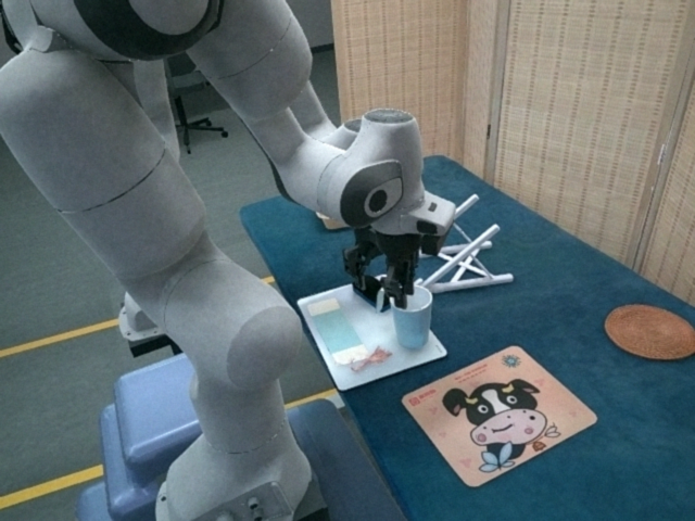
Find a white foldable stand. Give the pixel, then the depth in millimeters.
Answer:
[454, 282], 1157 millimeters

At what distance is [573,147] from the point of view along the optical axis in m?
1.43

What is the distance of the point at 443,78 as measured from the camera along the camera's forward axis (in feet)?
6.40

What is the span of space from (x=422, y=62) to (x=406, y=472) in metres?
1.52

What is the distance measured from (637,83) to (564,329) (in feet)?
2.13

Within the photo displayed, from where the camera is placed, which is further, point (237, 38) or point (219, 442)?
point (219, 442)

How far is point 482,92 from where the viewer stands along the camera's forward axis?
5.543ft

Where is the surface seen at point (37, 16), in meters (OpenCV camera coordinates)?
(-0.233, -0.183, 0.401)

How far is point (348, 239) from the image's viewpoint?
137.8cm

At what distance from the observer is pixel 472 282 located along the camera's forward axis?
45.37 inches

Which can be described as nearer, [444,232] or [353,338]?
[444,232]

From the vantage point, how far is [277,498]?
2.335 feet

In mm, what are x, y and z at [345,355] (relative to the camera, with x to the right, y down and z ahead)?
(-3, 180, 1012)

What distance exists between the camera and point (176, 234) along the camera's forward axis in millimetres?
482

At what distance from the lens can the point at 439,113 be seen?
2.02 metres

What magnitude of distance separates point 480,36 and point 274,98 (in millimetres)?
1365

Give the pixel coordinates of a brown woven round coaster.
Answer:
(658, 337)

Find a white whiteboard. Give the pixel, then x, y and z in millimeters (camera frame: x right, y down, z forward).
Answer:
[352,307], at (10, 100, 1135)

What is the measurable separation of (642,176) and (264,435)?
45.50 inches

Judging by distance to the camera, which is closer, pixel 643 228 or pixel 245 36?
pixel 245 36
